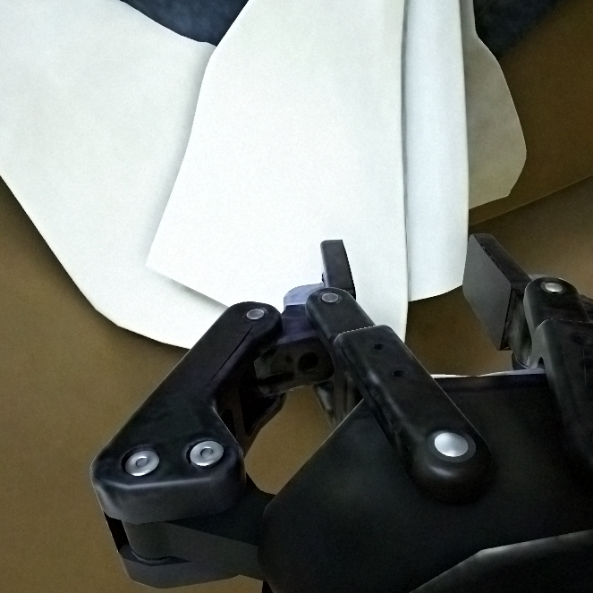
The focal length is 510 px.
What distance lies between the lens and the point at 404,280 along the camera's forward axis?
19.8cm

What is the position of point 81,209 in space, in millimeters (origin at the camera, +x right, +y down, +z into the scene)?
(-90, -36, 221)

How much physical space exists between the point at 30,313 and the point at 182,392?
15.6cm

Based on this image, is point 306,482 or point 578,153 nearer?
point 306,482

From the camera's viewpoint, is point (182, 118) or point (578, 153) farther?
point (578, 153)

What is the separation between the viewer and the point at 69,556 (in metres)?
0.206

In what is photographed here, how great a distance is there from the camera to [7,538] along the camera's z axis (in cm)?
19.4

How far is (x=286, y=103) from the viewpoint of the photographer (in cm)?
18.7

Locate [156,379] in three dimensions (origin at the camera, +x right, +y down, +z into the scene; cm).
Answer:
(-6.9, 4.1, 25.2)

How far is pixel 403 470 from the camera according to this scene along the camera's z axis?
0.079 meters

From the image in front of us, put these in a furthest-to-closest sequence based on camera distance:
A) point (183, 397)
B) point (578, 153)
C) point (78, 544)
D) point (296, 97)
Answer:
point (578, 153) → point (78, 544) → point (296, 97) → point (183, 397)

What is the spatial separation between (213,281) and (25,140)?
3.60 inches

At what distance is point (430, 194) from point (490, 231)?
0.720ft

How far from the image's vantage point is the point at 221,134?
0.202 m

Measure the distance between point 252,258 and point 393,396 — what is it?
132mm

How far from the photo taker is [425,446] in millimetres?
74

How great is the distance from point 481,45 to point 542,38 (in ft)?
0.249

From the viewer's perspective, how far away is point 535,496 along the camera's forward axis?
0.242 feet

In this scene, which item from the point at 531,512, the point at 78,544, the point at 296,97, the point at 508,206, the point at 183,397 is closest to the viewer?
the point at 531,512

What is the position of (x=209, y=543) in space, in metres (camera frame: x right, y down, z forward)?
(-0.014, 0.039, 0.080)

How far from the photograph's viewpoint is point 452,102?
0.177 m
